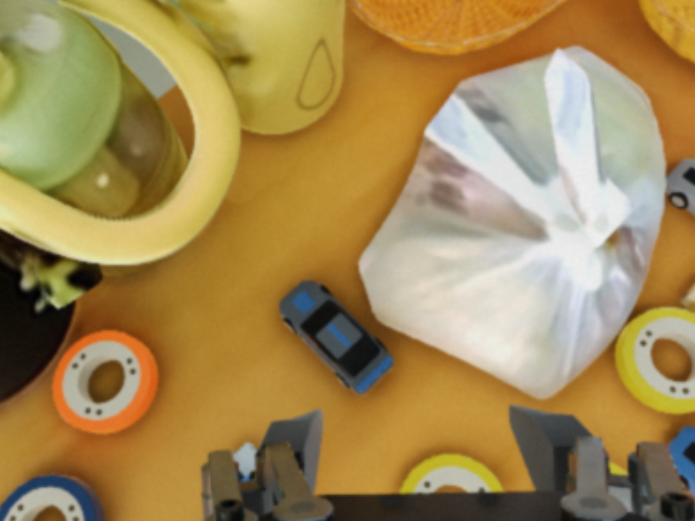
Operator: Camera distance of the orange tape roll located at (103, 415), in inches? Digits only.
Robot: 13.0
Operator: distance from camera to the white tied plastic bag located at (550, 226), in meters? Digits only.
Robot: 0.296
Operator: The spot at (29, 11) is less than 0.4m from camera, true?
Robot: yes
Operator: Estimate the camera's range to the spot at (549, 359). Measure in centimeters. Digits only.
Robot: 30.8
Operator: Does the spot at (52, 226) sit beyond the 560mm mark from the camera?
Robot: no
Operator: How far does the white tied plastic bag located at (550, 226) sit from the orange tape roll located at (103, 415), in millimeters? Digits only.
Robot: 240
